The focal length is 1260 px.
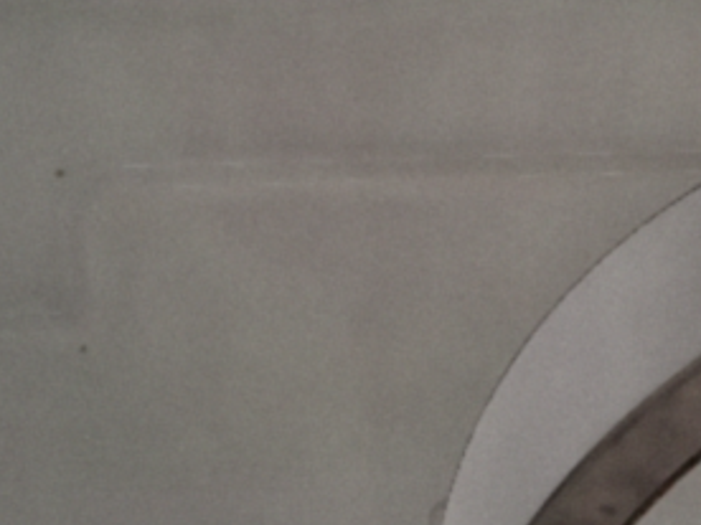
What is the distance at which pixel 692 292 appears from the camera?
3.06 inches

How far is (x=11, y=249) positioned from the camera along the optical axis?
0.562 feet

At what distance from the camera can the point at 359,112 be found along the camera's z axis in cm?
16.2

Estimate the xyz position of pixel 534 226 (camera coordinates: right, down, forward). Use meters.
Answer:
(0.024, -0.005, 0.164)

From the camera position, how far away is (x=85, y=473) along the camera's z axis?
7.07 inches

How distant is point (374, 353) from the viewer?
0.17 meters

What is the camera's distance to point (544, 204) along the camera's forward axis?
16.3 cm

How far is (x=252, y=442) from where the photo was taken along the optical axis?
0.18 m

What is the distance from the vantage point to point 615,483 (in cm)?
7.3

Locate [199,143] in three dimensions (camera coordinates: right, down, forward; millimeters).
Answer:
(-19, -16, 165)

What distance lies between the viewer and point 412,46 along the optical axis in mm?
159

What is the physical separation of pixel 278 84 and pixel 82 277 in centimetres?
3.7

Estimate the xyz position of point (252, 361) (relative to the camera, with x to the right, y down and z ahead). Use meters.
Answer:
(-0.013, 0.013, 0.173)

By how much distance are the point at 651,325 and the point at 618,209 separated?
0.284 ft
